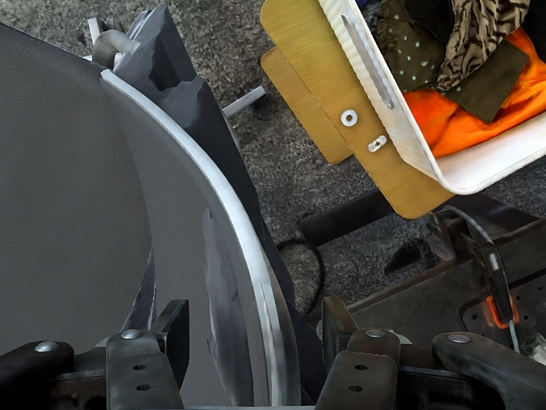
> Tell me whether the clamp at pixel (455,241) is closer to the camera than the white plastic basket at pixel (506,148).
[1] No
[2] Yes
[1] No
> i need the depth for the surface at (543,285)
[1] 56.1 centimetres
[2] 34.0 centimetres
[1] 56.1 centimetres
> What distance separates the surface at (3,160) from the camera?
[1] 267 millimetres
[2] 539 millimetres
[2] 539 millimetres
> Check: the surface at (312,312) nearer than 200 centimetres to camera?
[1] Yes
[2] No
[1] Yes
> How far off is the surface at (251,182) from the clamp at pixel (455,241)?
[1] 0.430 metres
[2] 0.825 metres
[1] 0.430 metres
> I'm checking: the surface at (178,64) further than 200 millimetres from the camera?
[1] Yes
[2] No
[1] Yes
